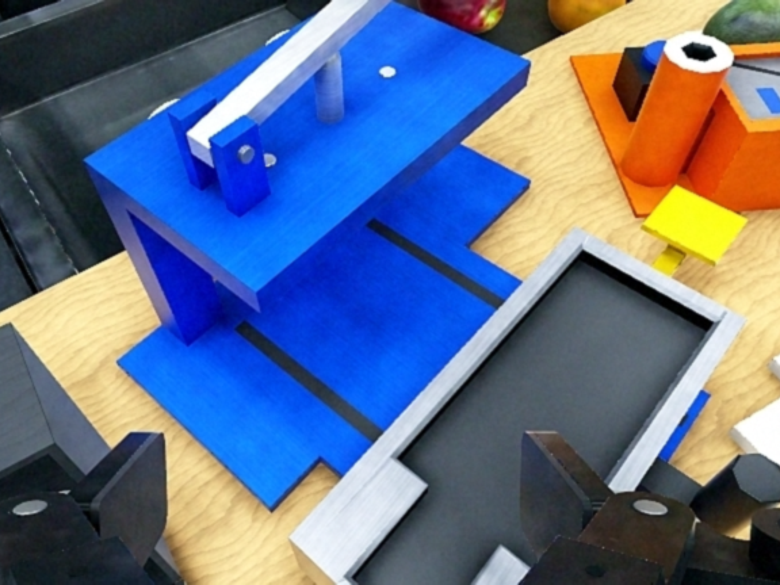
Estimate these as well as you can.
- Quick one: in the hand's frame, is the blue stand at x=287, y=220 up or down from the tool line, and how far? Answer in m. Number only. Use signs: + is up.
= 0.054
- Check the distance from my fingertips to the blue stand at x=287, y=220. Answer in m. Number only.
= 0.107
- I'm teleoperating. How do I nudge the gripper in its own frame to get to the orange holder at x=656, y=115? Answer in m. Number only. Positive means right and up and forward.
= 0.172, 0.111, 0.232
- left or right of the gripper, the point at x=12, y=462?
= left
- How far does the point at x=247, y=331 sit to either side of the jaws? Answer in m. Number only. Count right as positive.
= -0.053
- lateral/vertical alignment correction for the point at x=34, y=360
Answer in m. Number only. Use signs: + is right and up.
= -0.094, 0.012
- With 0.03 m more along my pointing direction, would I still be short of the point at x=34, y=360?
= Yep
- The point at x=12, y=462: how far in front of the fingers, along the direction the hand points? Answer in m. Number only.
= 0.012
